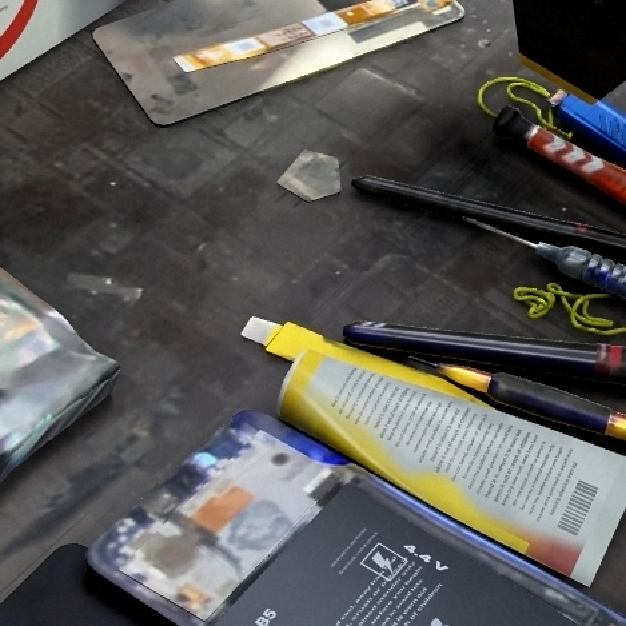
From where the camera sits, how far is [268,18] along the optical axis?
68.2cm

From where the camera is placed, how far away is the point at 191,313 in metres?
0.58

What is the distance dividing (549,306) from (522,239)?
32 mm

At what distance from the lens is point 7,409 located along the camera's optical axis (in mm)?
522

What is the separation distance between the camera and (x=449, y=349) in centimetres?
56.3

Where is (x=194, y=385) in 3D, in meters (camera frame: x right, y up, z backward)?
(-0.045, -0.027, -0.557)

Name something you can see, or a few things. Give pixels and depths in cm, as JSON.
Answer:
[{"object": "loose phone screen", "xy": [272, 8], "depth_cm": 68.6}, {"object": "open black phone", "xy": [279, 569], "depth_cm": 49.5}, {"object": "glue tube", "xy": [517, 470], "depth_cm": 53.1}]

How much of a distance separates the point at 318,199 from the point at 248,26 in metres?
0.11

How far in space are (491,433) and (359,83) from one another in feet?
0.65

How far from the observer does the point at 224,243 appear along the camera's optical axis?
0.60 metres

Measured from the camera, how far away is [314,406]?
52.9cm

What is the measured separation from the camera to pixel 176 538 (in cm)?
49.8

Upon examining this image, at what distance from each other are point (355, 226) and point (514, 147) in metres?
0.09

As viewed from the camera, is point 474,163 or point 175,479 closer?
point 175,479

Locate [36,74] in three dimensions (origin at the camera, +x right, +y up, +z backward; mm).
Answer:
(-123, 107, -655)

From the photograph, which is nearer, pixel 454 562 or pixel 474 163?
pixel 454 562

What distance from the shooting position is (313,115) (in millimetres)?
649
